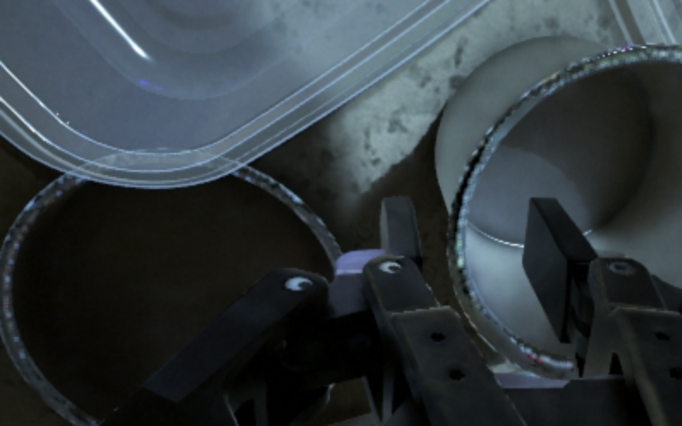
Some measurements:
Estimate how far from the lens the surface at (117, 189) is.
0.253 metres
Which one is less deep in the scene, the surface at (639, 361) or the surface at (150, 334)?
The surface at (639, 361)
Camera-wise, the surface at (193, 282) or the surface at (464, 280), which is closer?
The surface at (464, 280)
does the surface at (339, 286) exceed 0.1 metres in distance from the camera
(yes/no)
Yes
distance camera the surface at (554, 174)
0.252 metres
